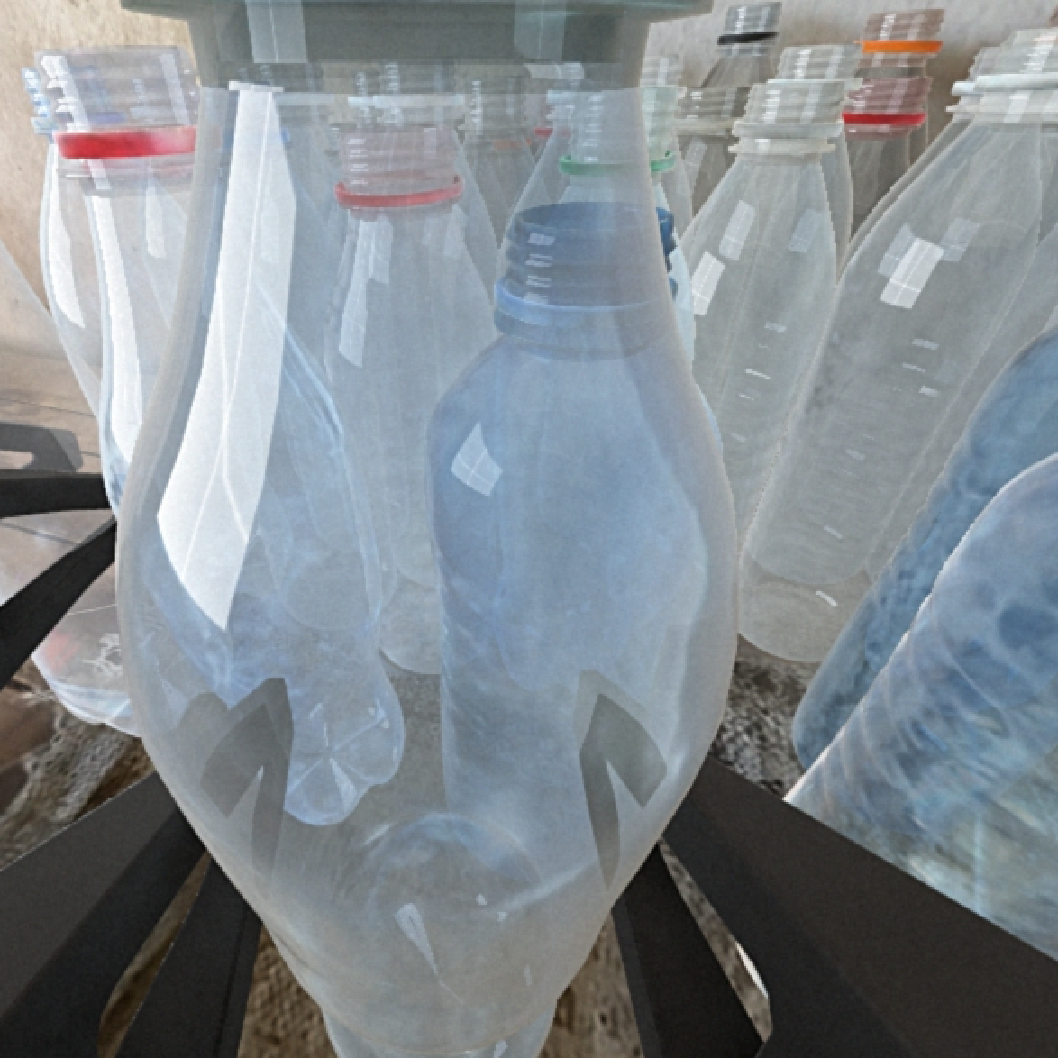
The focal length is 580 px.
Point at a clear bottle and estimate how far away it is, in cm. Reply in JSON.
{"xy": [359, 671], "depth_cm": 3.3}
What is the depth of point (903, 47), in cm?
26.5
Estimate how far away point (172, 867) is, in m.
0.06
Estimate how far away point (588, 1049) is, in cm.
17.0
